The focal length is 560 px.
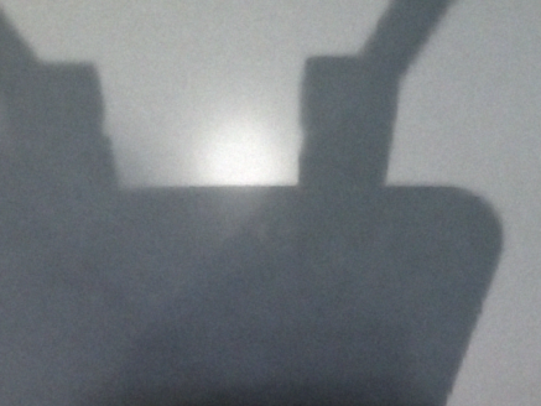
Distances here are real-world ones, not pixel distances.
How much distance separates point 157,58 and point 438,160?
50mm

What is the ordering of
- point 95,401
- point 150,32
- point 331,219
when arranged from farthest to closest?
point 95,401 → point 331,219 → point 150,32

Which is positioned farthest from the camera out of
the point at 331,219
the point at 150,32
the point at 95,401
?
the point at 95,401

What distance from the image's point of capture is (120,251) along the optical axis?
0.104 m

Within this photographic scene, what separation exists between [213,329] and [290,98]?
5.4cm

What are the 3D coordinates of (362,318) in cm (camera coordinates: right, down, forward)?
(1.9, 2.4, 11.9)

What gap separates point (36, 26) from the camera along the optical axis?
78 millimetres

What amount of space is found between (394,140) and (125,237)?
0.050 metres

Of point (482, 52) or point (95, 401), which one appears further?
point (95, 401)

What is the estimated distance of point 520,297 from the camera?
11.8 cm

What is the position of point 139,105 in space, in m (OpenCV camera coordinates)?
(-0.021, -0.015, 0.087)

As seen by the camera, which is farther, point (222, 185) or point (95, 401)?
point (95, 401)

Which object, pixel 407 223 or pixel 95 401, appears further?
pixel 95 401

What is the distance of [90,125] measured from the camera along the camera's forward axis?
8.8cm

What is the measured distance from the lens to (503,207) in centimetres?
10.4

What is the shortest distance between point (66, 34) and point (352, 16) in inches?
1.63

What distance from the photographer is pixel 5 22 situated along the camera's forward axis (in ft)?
0.254

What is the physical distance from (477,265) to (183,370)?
0.066 m

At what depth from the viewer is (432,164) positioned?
0.319ft

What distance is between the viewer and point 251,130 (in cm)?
9.1

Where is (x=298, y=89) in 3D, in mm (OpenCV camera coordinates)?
(4, -18, 87)

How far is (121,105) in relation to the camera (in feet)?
0.283
